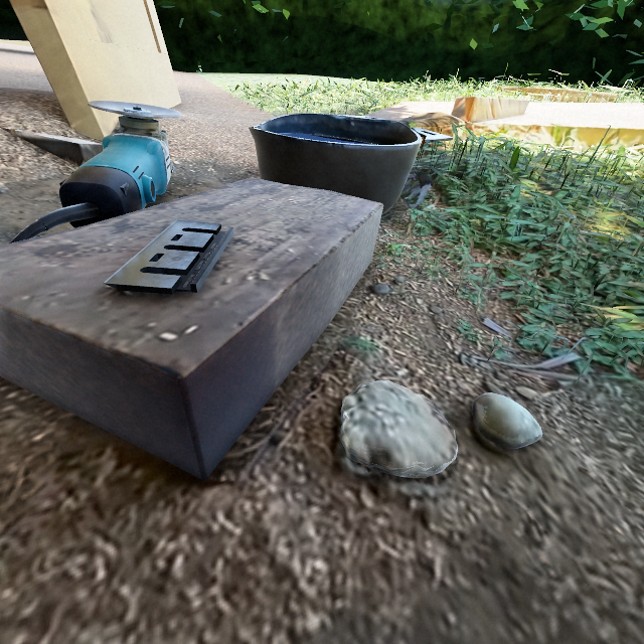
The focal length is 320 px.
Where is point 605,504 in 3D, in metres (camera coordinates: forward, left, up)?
(0.157, -0.141, -0.091)

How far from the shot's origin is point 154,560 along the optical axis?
0.117 meters

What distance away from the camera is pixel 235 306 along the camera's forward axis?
13.6cm

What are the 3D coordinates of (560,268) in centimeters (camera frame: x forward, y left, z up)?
(32.8, -24.8, 5.6)

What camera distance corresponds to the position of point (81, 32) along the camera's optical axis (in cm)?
47.7

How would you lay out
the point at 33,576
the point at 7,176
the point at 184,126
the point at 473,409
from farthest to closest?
the point at 184,126, the point at 7,176, the point at 473,409, the point at 33,576

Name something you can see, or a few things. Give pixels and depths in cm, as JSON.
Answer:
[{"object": "black cord", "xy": [86, 210], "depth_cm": 25.4}, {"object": "slotted metal planer blade", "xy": [151, 268], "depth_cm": 14.6}, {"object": "rough grey stone", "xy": [423, 440], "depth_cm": 15.0}, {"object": "smooth stone", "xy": [507, 424], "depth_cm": 17.0}, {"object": "teal angle grinder", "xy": [115, 183], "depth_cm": 26.9}]

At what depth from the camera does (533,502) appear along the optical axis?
0.500ft

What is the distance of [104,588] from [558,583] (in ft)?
0.571

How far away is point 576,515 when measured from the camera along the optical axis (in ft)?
0.490

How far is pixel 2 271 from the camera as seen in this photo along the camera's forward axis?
142mm

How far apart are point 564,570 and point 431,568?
5.7 centimetres

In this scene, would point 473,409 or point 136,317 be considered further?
point 473,409

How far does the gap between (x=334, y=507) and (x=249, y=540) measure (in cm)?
3.8

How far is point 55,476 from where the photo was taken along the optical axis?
0.135 meters

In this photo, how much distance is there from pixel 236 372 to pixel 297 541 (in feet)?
0.238

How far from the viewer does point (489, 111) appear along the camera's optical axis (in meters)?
0.660

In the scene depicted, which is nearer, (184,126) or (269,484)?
(269,484)
